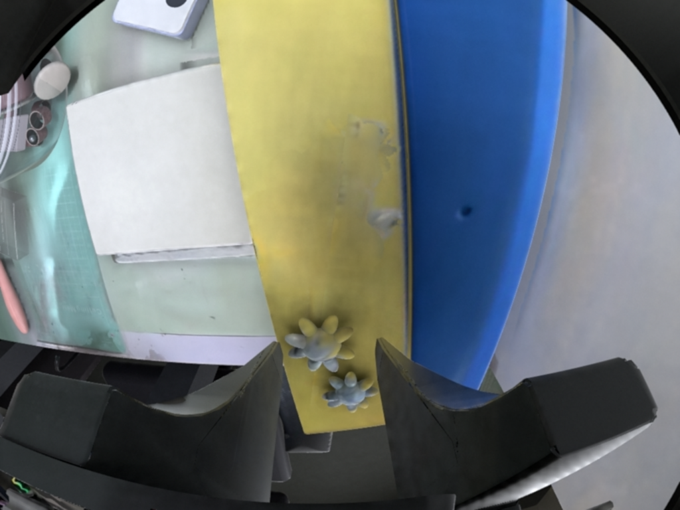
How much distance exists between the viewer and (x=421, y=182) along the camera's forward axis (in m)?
0.125

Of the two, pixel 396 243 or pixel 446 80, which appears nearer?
pixel 446 80

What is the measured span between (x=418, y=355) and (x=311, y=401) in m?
0.061

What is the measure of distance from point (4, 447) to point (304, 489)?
1946mm

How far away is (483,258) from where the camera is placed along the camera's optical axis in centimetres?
13.8

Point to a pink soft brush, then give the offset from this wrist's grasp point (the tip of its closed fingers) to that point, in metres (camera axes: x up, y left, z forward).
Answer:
(20, 323), offset (-0.030, 0.294, 0.081)

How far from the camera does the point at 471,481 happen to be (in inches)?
1.81

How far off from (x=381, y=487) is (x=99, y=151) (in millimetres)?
1931

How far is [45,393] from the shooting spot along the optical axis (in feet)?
0.104

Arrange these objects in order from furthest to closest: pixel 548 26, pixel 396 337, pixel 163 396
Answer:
pixel 163 396 → pixel 396 337 → pixel 548 26

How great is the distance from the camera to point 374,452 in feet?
4.624

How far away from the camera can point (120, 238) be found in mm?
186

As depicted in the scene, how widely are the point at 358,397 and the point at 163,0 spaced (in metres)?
0.236

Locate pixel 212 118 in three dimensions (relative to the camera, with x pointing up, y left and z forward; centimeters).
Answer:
(7.1, 6.7, 16.3)

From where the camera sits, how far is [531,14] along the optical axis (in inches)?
3.85

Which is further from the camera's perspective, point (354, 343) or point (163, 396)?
point (163, 396)

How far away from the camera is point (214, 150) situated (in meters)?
0.169

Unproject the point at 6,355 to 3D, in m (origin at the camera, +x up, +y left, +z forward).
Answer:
(-0.177, 0.588, 0.390)
